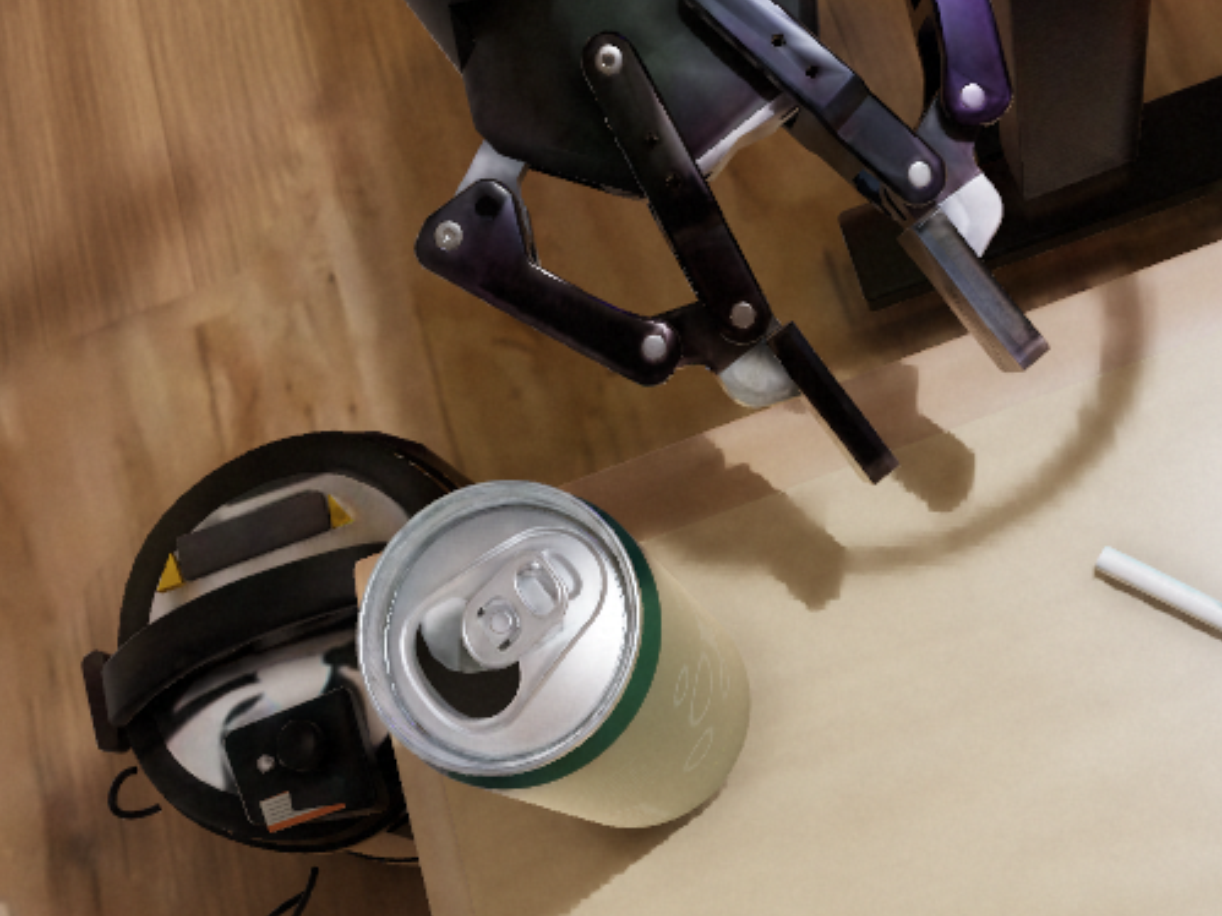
Q: What would you say the width of the green can is?
A: My estimate is 5.4 cm.
